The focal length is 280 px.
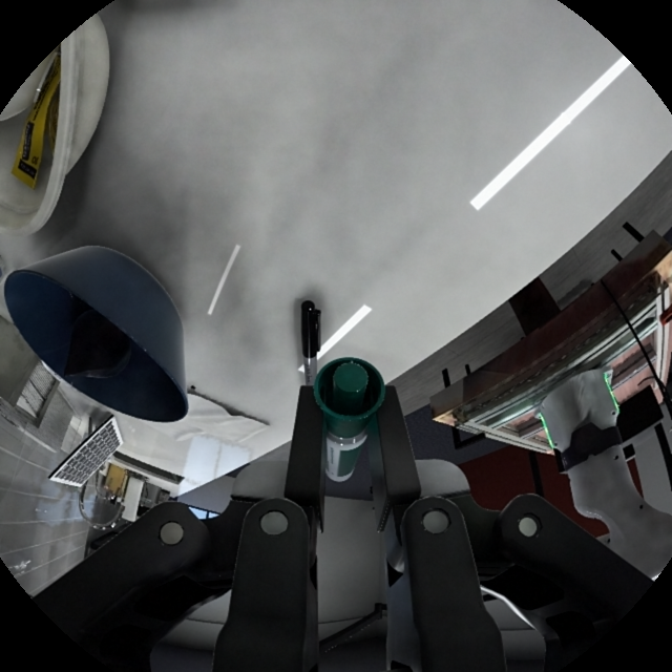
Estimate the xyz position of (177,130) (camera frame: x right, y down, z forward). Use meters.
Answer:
(-0.078, -0.102, 0.095)

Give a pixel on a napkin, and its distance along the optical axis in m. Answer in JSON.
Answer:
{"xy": [222, 420], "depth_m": 0.344}

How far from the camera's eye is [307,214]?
0.442 ft

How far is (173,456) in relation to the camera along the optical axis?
0.607 metres

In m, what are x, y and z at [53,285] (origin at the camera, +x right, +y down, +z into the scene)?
(-0.231, -0.042, 0.139)

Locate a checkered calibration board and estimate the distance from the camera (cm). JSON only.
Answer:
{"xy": [66, 470], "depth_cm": 31.9}

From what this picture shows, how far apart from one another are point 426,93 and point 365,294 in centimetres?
12.2

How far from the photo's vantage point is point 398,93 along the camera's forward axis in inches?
3.35

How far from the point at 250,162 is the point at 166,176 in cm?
5.0

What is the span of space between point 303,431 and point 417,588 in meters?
0.043

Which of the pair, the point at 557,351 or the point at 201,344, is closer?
the point at 201,344

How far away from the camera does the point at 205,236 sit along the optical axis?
144mm

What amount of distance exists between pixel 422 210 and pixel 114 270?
0.582 feet

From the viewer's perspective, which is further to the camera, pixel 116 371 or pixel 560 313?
pixel 560 313

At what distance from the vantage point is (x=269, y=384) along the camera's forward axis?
0.267 meters

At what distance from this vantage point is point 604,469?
9.46 inches

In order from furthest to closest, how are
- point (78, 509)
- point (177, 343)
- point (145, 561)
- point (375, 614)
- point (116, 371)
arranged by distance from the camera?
point (78, 509) > point (375, 614) > point (116, 371) > point (177, 343) > point (145, 561)

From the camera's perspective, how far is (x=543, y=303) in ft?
1.437

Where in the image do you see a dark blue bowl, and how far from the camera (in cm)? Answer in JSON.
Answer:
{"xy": [138, 306], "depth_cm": 12.8}

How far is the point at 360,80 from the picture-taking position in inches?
3.21

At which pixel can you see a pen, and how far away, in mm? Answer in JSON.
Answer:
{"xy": [310, 331], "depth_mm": 186}
